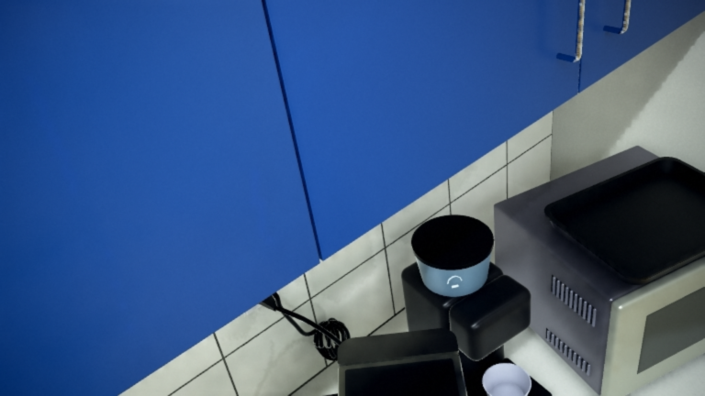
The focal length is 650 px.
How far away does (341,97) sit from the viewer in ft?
2.091

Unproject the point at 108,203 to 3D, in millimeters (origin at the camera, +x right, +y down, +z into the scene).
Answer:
(-195, 4, 516)

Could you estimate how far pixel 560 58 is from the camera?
85.6 centimetres

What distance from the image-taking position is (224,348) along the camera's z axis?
1.168m

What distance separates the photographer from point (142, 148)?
20.38 inches

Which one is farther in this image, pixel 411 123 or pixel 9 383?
pixel 411 123

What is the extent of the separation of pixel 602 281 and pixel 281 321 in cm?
58.9

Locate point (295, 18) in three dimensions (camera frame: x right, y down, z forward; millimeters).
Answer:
(-50, -158, 568)

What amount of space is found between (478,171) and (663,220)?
417 millimetres

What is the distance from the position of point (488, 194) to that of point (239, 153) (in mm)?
1065

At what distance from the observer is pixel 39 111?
456 mm

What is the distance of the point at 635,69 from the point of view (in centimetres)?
138.2

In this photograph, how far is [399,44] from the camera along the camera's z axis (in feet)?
2.173

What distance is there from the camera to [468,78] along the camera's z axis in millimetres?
755

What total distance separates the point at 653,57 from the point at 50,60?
123.6 centimetres

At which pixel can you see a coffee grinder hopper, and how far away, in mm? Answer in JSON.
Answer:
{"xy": [458, 239], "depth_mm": 1130}

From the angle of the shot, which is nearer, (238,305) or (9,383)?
(9,383)

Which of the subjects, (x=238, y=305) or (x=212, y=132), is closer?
(x=212, y=132)

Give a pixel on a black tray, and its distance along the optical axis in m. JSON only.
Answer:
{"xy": [645, 238], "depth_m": 1.176}
